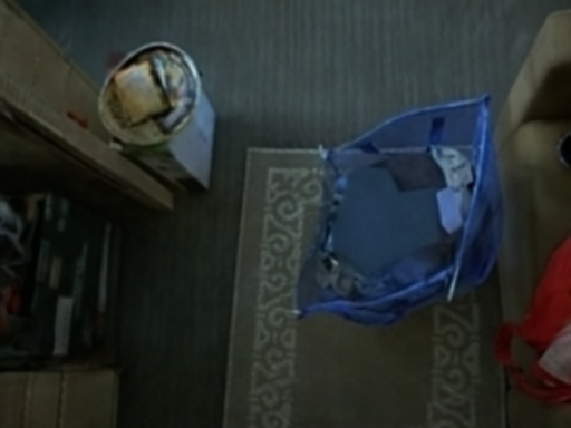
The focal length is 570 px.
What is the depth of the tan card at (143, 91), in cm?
139.2
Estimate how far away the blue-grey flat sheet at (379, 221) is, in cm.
116.5
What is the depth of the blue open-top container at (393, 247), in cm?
114.0
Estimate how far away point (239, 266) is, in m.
1.690
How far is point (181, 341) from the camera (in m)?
1.676
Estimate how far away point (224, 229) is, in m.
1.732
